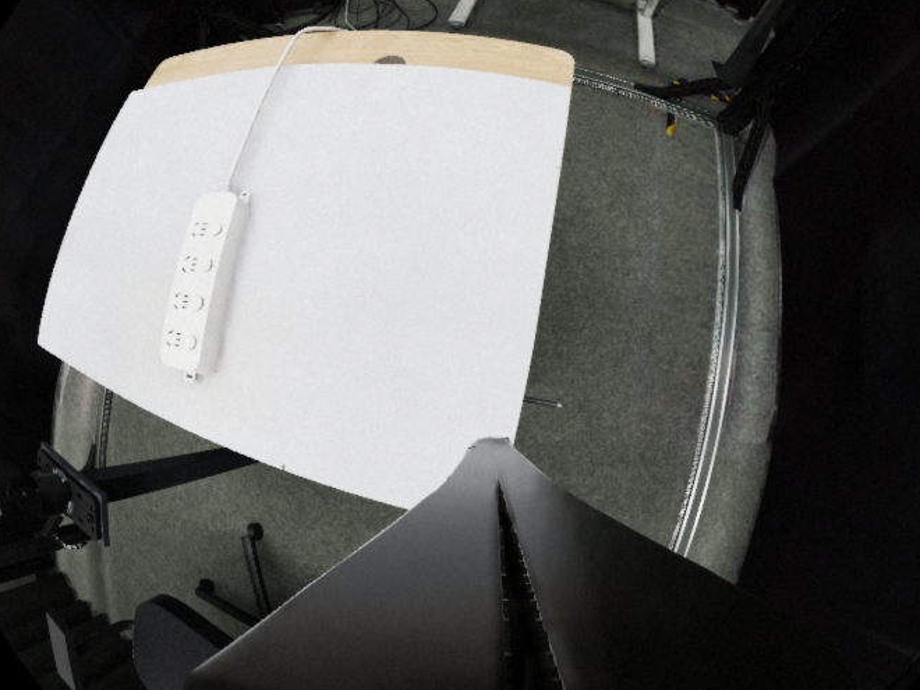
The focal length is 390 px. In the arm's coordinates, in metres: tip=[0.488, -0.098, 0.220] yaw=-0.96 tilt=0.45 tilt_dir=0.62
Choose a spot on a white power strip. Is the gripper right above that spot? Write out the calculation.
White power strip: pixel (191, 329)
Going straight down, the gripper lands at: (480, 406)
Offset right in the picture ≈ -0.304 m
Offset up in the picture ≈ 0.068 m
Picture right, in the arm's axes = (cos(yaw), sin(yaw)) = (cos(-0.96), sin(-0.96)) = (0.574, -0.819)
Picture up, in the arm's axes = (-sin(yaw), cos(yaw)) = (0.819, 0.574)
Move = offset right × picture right + offset up × picture up = -0.304 × (0.574, -0.819) + 0.068 × (0.819, 0.574) = (-0.119, 0.288) m
Goal = tip + move = (0.488, -0.098) + (-0.119, 0.288) = (0.369, 0.190) m
Distance to move = √((-0.119)² + 0.288²) = 0.312 m
Lined up (within 0.02 m)? 0.312 ≥ 0.02, so no
